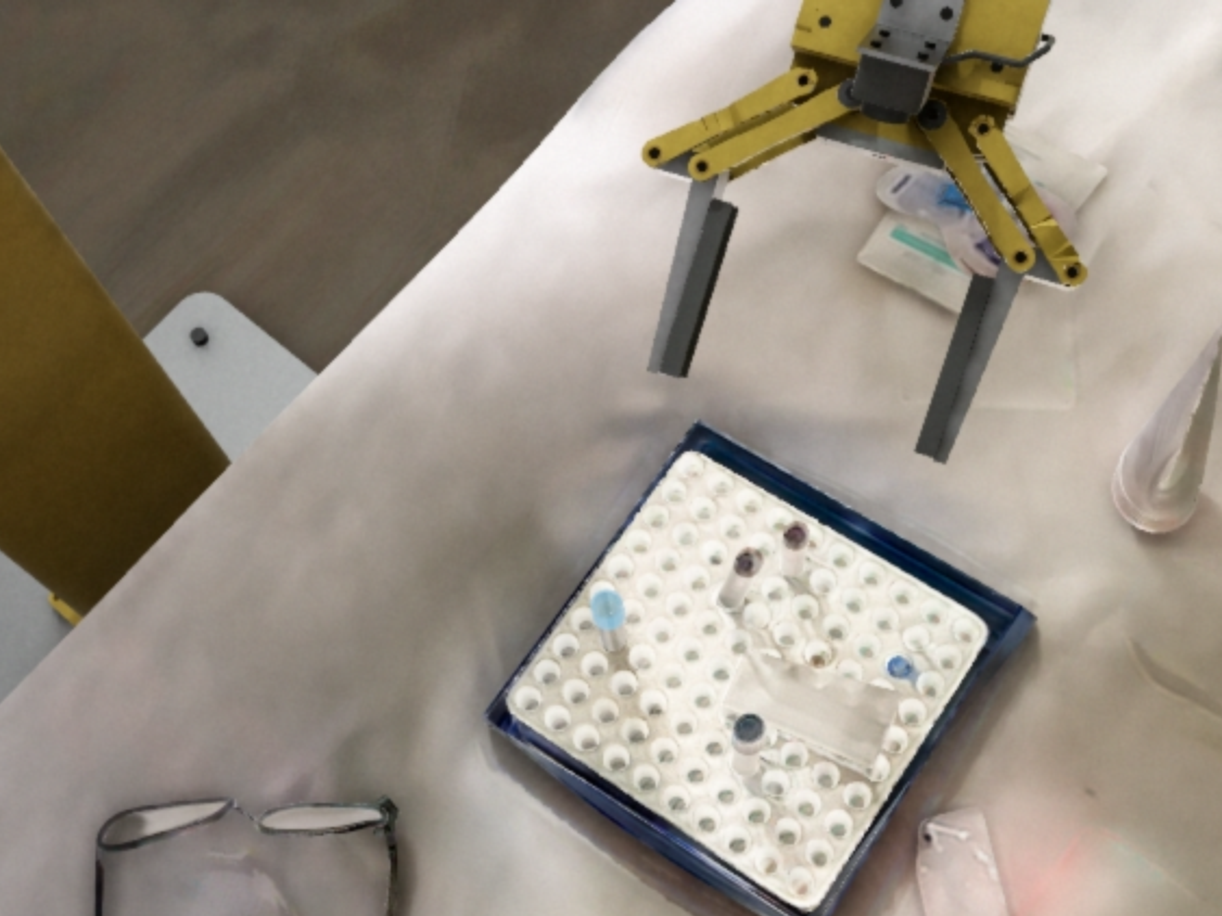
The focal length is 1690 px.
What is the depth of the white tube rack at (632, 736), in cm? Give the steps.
True span ≈ 16.7 cm
Edge pixels: (592, 574), (902, 771)
Span in pixels = √((902 − 592)² + (771 − 574)²) = 367 px
Distance from the camera = focal length × true span / span in pixels = 1690 × 16.7 / 367 = 76.9 cm
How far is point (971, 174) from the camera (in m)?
0.593
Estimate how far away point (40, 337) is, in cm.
97.9
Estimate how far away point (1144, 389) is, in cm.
81.9
